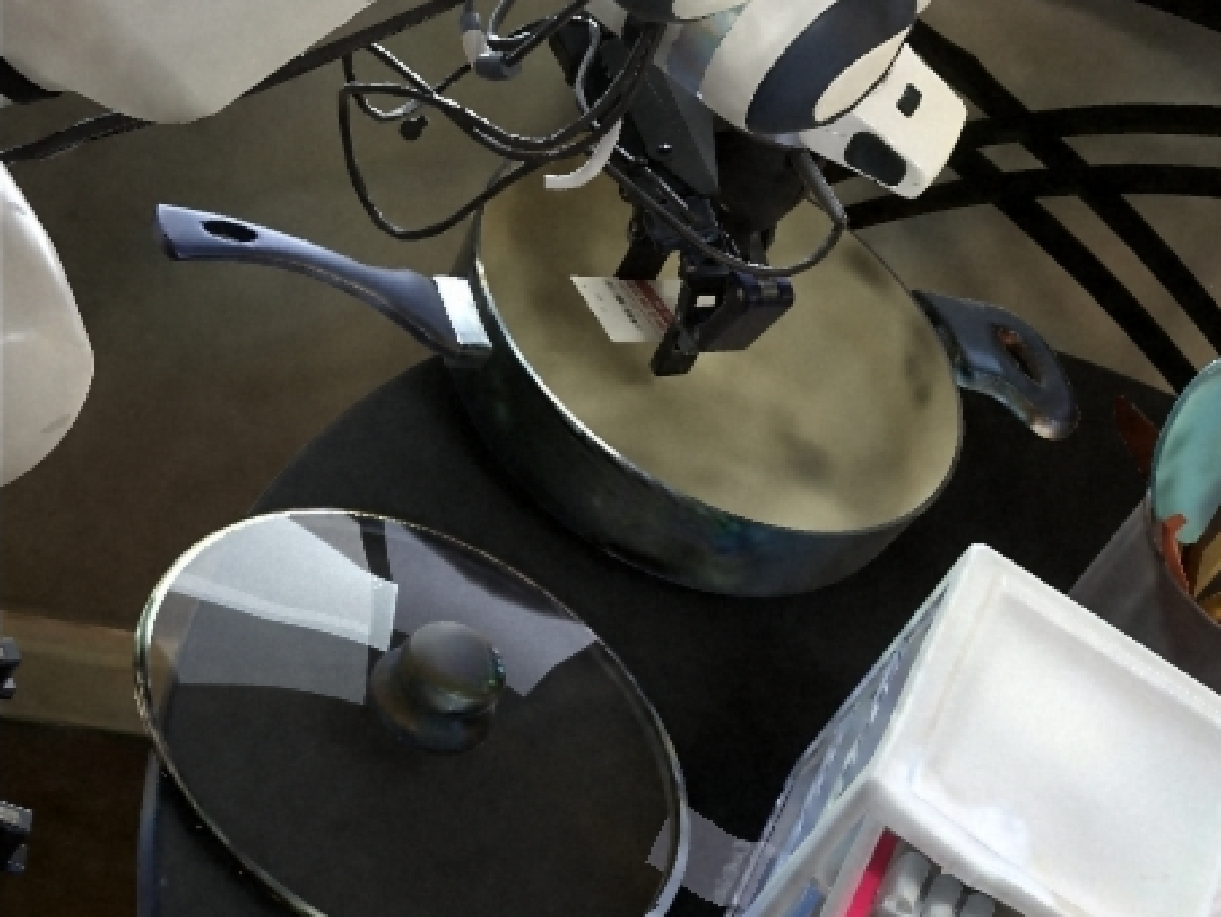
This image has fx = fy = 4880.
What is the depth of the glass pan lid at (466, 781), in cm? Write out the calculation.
Physical size: about 27.4 cm
Edge pixels: (158, 577), (664, 913)
Size in the image = sqrt((664 - 158)^2 + (913 - 577)^2) = 607 px
Depth = focal length * physical size / size in the image = 4880 * 27.4 / 607 = 220.3 cm
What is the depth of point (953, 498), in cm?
255.4
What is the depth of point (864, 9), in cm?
219.8
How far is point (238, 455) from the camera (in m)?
3.055
